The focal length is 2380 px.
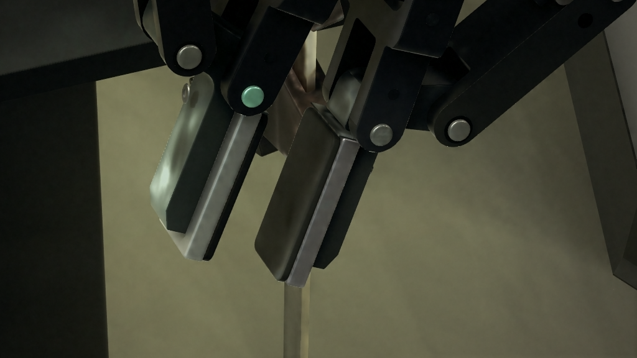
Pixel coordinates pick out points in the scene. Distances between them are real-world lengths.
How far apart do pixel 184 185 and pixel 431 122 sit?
0.194 ft

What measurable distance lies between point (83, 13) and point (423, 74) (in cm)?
54.9

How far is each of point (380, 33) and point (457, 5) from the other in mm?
20

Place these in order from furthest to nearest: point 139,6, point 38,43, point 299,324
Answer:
1. point 299,324
2. point 38,43
3. point 139,6

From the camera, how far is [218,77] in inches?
20.94

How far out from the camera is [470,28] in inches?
22.14

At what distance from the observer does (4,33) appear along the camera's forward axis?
106.3 centimetres

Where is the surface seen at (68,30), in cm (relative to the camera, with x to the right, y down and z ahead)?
(-11.2, -6.7, 106.6)

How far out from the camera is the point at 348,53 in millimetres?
555

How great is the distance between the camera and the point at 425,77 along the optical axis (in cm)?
55.6

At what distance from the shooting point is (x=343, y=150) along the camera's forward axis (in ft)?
1.793

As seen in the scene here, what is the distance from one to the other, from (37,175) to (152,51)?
17.4cm

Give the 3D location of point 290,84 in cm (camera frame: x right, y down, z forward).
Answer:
(-1.3, -4.4, 109.7)

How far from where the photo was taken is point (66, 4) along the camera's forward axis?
1.075 metres

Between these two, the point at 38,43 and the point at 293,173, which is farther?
the point at 38,43

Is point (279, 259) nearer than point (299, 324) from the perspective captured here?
Yes

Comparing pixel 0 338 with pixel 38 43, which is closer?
pixel 38 43

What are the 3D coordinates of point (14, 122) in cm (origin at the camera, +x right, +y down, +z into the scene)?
(-15.0, -2.8, 118.0)

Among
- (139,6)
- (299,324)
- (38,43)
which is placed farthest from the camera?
(299,324)

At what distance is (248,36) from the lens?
525 millimetres

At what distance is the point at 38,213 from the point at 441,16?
0.736 metres

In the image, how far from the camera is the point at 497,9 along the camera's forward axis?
561 millimetres
